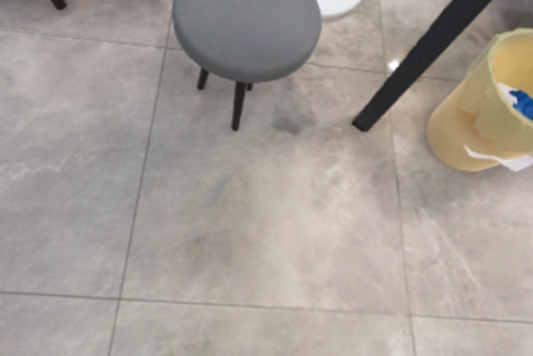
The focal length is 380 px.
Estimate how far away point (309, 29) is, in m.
0.690
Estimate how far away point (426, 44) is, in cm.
64.2
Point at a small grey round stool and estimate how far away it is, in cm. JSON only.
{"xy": [272, 17], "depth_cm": 68.5}
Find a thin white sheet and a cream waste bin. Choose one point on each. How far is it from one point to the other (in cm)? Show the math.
Thin white sheet: at (515, 163), depth ≈ 82.0 cm
Cream waste bin: at (481, 113), depth ≈ 73.0 cm
Offset in the image plane ≈ 16.4 cm
Depth offset = 82.0 − 73.0 = 9.0 cm
Distance = √(offset in the image plane² + depth offset²) = √(16.4² + 9.0²) = 18.7 cm
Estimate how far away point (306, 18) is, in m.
0.697
